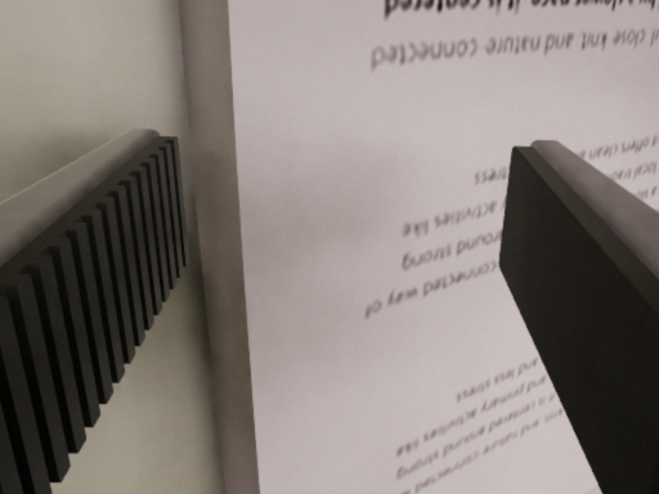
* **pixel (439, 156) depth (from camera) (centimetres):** 15.3
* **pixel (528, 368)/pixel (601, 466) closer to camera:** pixel (601, 466)
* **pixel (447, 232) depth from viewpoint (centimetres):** 16.3
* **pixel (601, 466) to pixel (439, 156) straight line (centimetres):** 10.0
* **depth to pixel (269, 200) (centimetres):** 13.2
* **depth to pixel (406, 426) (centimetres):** 17.7
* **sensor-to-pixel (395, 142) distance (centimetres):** 14.5
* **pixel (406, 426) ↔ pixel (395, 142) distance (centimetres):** 7.7
